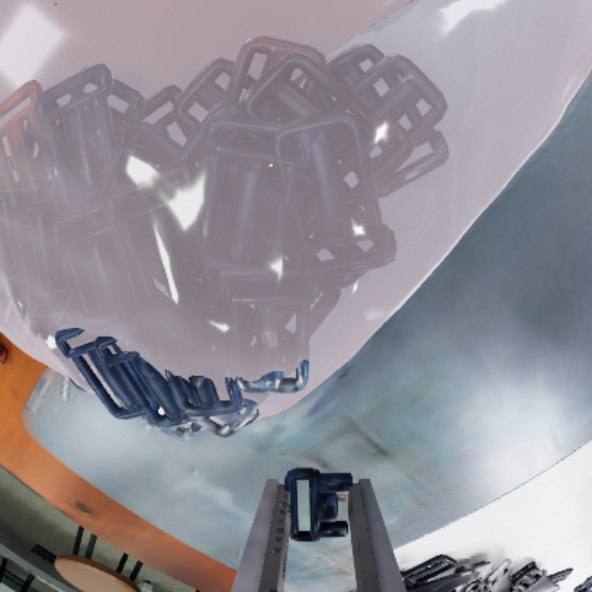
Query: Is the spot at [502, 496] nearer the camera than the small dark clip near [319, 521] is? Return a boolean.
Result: False
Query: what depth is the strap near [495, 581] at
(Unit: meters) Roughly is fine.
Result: 0.18 m
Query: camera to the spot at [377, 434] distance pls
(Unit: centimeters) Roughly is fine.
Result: 15 cm
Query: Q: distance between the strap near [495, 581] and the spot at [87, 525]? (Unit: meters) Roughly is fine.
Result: 0.30 m
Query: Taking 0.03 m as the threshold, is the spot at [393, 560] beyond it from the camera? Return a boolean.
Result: True
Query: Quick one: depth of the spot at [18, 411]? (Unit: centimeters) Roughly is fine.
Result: 16 cm
